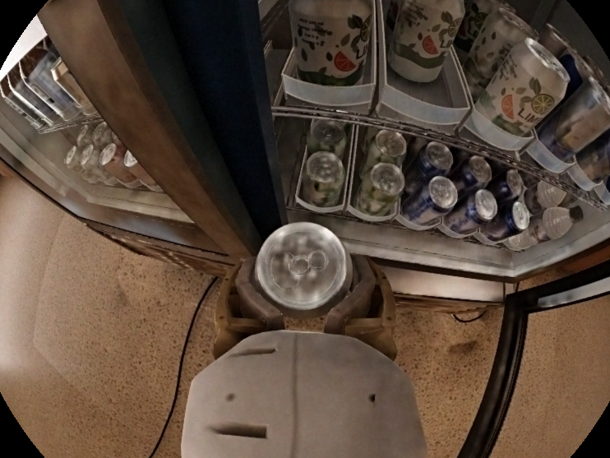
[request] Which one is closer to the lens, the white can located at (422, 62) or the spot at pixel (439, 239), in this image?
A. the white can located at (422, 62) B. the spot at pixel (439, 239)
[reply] A. the white can located at (422, 62)
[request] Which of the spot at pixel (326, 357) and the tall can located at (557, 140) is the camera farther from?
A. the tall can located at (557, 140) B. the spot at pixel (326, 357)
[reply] A. the tall can located at (557, 140)
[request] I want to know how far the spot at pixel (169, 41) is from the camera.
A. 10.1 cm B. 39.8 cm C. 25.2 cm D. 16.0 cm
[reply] A. 10.1 cm
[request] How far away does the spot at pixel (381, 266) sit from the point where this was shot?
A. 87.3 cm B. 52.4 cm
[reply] B. 52.4 cm
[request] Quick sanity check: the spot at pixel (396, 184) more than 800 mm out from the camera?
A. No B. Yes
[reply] A. No
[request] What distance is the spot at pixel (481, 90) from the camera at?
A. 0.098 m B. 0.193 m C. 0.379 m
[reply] B. 0.193 m
